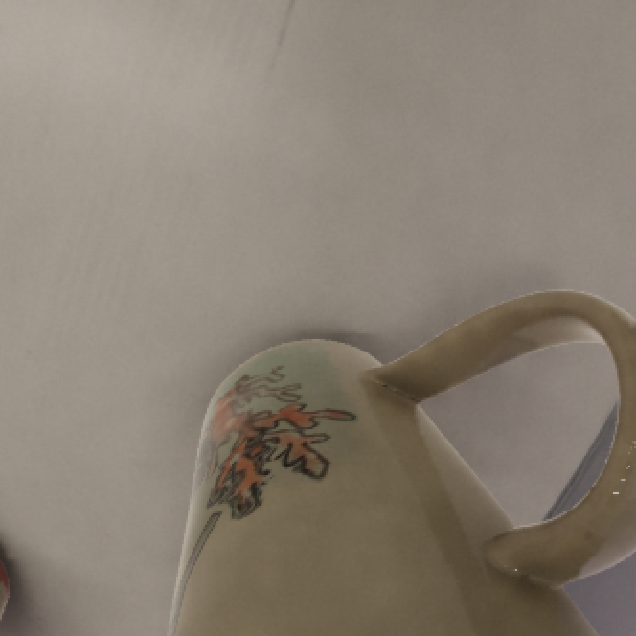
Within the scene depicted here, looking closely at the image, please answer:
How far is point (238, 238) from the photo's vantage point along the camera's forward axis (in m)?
0.196

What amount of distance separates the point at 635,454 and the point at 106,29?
0.616ft

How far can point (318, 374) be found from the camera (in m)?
0.159

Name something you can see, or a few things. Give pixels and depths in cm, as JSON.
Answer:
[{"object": "cream patterned mug", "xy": [280, 633], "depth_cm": 7.4}]

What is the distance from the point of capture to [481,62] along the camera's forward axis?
187mm

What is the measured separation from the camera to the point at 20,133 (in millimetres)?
169

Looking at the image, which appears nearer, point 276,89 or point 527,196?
point 276,89

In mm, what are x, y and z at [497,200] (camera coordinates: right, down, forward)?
(70, -44, 206)

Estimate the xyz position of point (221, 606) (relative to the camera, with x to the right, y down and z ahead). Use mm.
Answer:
(-15, 49, 86)

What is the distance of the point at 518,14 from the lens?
7.18 inches

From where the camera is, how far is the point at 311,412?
0.448ft

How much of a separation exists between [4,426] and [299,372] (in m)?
0.138

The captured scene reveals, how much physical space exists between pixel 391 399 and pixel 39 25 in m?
0.167

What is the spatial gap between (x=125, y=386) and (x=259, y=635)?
0.500ft

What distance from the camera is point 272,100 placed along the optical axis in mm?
181

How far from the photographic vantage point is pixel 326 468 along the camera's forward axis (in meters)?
0.112

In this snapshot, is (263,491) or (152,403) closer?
(263,491)

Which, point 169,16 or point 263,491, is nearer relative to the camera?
point 263,491
